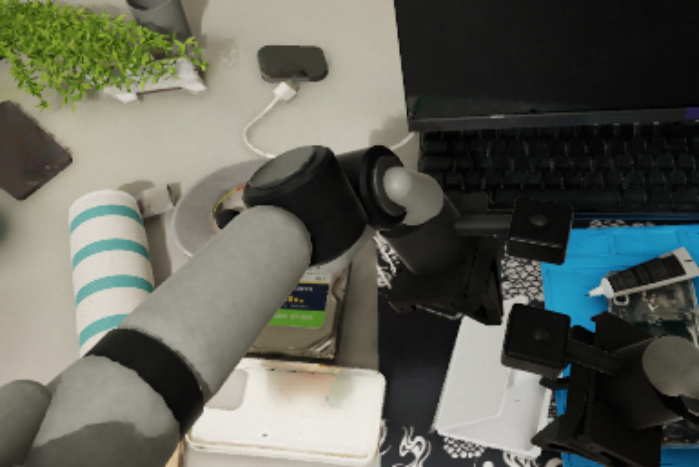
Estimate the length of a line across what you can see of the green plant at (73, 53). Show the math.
Real size ≈ 10.2 cm
Edge pixels: (67, 103), (79, 11)
Apparent size = √((79 - 67)² + (103 - 11)²) = 93 px
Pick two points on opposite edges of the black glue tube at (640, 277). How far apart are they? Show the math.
Real size ≈ 10.5 cm
Edge pixels: (586, 296), (693, 260)
Apparent size = √((693 - 586)² + (296 - 260)²) = 113 px
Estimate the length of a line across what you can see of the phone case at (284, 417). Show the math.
Real size ≈ 8.6 cm
Edge pixels: (281, 457), (290, 361)
Apparent size = √((290 - 281)² + (457 - 361)²) = 96 px
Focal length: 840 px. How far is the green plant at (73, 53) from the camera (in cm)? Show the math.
Depth = focal length · real size / apparent size = 840 · 10.2 / 93 = 92.1 cm
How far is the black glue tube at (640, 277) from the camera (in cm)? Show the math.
Depth = focal length · real size / apparent size = 840 · 10.5 / 113 = 78.1 cm
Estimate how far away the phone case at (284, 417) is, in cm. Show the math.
Depth = focal length · real size / apparent size = 840 · 8.6 / 96 = 75.2 cm
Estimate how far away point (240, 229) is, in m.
0.48
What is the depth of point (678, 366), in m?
0.52
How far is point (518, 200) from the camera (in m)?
0.61
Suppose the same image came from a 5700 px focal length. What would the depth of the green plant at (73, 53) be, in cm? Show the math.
Depth = focal length · real size / apparent size = 5700 · 10.2 / 93 = 625.2 cm
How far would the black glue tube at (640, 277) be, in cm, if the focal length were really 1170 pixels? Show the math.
Depth = focal length · real size / apparent size = 1170 · 10.5 / 113 = 108.7 cm
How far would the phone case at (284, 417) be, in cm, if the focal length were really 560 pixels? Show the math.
Depth = focal length · real size / apparent size = 560 · 8.6 / 96 = 50.2 cm
